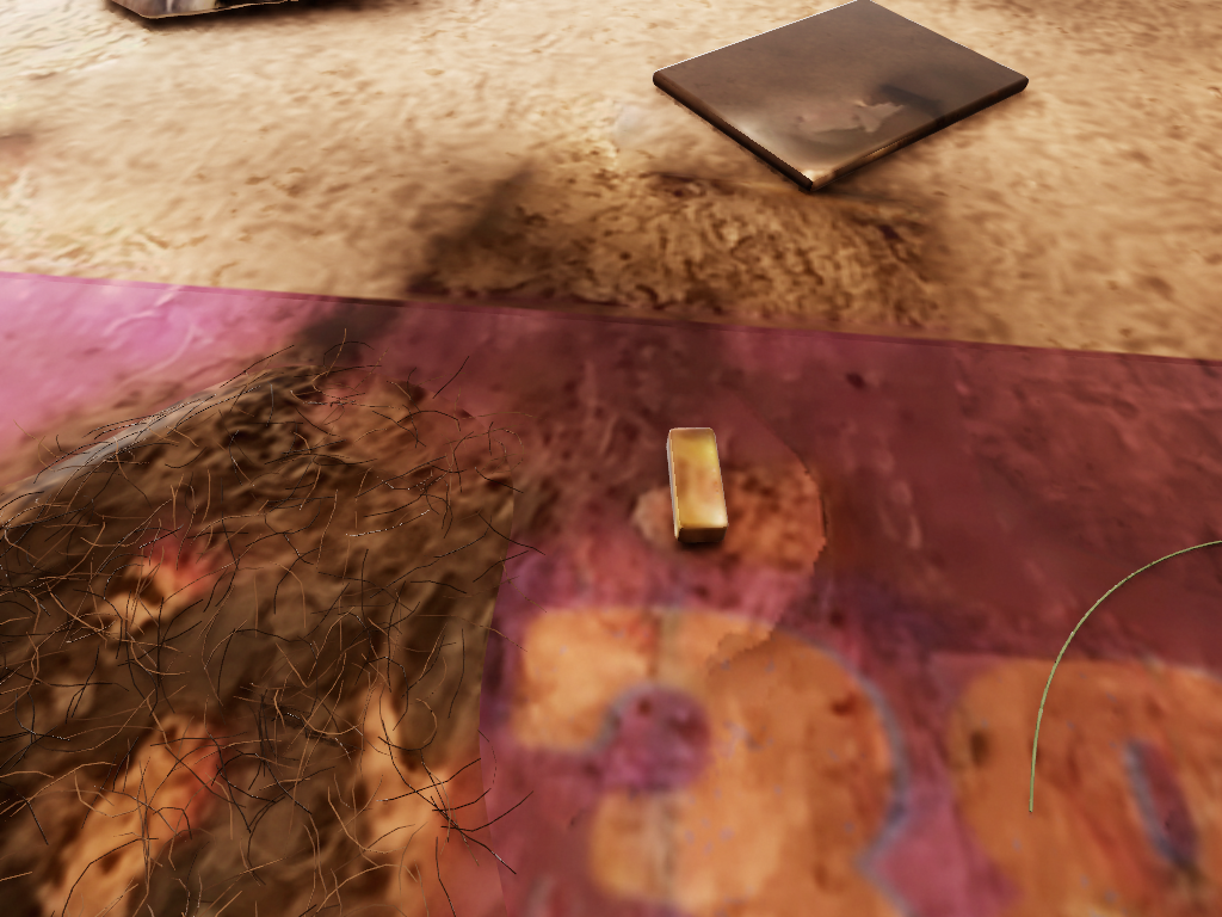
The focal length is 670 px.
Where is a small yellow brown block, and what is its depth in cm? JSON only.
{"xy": [697, 480], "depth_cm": 29.1}
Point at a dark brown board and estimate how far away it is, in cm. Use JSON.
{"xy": [832, 117], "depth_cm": 46.7}
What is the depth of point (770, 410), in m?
0.33
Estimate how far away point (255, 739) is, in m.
0.24
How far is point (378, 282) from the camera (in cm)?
38.1
